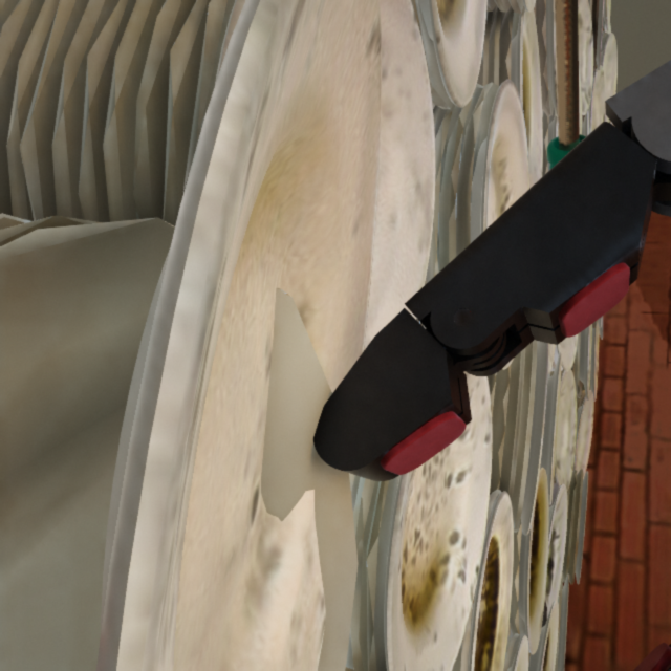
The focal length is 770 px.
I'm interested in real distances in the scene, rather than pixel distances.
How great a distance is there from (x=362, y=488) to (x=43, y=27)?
0.864ft

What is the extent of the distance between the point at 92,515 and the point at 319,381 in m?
0.09

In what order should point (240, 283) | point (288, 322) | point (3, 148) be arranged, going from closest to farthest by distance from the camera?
point (240, 283)
point (288, 322)
point (3, 148)

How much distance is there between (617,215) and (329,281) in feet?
0.30

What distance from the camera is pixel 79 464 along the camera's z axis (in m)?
0.17

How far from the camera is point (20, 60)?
29.8 cm

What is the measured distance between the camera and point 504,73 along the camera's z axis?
0.75m

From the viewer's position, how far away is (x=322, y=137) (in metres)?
0.19

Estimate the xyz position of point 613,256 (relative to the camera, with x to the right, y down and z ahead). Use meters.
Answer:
(0.086, -0.024, 0.238)

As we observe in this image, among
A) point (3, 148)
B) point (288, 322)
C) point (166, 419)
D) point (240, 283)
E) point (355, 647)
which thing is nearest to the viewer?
point (166, 419)

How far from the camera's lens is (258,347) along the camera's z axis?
8.20 inches

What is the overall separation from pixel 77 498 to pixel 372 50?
137 millimetres

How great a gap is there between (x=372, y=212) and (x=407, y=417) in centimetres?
7.3

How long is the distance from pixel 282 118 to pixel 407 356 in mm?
132

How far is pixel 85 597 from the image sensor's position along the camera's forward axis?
18.6cm

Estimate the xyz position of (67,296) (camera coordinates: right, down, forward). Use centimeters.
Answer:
(-5.2, -0.8, 15.0)

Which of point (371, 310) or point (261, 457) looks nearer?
point (261, 457)

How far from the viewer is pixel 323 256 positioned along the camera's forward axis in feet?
0.78

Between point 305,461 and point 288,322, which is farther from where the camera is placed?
point 305,461

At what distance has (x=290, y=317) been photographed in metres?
0.23

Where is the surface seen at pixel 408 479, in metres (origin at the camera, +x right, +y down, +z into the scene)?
(0.038, 0.076, 0.407)

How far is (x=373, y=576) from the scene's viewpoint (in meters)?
0.40

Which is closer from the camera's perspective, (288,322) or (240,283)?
(240,283)
